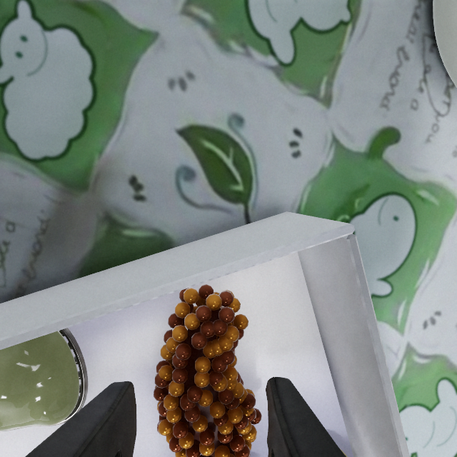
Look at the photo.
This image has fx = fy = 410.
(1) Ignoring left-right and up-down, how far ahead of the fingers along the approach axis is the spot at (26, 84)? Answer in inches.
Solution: 1.3 in.
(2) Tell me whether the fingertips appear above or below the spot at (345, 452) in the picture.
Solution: Above.
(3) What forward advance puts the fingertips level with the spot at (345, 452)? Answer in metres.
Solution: 0.012 m.
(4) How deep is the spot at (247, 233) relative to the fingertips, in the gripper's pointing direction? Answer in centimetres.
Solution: 1.3 cm.
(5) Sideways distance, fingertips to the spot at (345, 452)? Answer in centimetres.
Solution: Right 4.1 cm.
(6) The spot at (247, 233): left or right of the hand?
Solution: Right.
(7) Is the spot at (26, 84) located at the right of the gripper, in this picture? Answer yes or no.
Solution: No.
